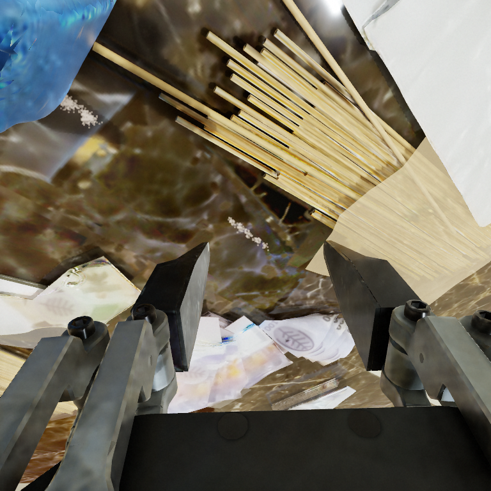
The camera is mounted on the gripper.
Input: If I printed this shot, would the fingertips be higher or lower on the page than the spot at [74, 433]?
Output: Higher.
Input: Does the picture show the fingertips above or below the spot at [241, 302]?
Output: Above.
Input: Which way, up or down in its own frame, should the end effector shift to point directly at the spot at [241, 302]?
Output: Down.
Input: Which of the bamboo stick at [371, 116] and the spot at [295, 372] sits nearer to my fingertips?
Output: The bamboo stick at [371, 116].
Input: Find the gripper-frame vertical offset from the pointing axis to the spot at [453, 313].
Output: 7.5 inches down.
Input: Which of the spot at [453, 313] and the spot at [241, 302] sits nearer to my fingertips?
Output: The spot at [241, 302].
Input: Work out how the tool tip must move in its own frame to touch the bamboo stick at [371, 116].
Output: 2.5 inches to the right; 1.9 inches up; 3.0 inches forward.
